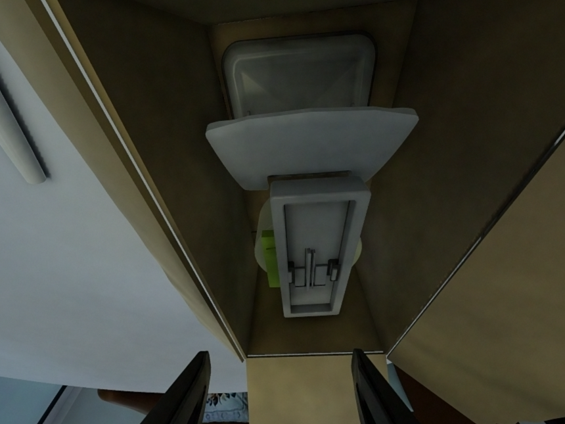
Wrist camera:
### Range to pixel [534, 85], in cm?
That's 6.0 cm.

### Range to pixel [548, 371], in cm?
That's 9.9 cm.

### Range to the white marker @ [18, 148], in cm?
That's 16.2 cm.

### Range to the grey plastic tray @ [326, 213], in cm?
That's 13.1 cm.

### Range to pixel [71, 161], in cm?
That's 18.3 cm.

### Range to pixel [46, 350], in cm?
That's 53.5 cm.

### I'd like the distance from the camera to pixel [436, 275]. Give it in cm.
Somewhere near 11.4 cm.

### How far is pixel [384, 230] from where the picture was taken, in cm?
It's 17.2 cm away.

